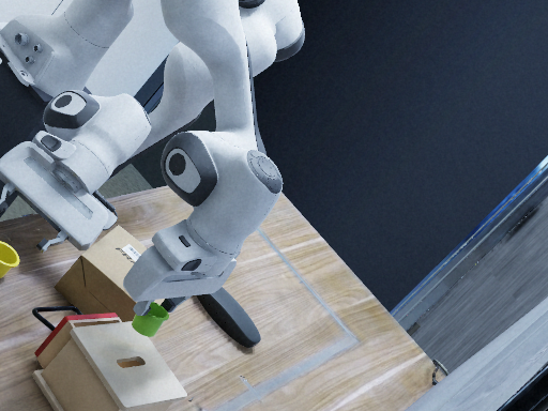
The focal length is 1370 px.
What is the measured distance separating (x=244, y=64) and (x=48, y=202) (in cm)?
42.9

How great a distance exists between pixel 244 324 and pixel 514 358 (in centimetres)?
81.3

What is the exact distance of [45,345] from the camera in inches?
81.16

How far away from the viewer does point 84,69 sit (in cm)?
269.2

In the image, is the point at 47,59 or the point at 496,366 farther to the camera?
the point at 47,59

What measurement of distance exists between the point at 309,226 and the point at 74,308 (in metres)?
0.984

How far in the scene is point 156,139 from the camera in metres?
2.396

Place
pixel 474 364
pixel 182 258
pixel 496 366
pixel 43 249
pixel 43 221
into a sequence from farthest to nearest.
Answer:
pixel 43 221
pixel 43 249
pixel 182 258
pixel 496 366
pixel 474 364

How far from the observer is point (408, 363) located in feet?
9.471

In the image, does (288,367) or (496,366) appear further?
(288,367)

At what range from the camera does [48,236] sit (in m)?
2.352

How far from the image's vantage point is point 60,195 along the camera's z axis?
223.8 cm

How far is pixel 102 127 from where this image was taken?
2264 mm

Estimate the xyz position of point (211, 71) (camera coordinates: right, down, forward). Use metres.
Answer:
(-0.093, -0.200, 2.052)

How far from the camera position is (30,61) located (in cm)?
267.9

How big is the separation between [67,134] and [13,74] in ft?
1.502

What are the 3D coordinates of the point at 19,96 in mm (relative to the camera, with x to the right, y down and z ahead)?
(-497, -212, 2706)
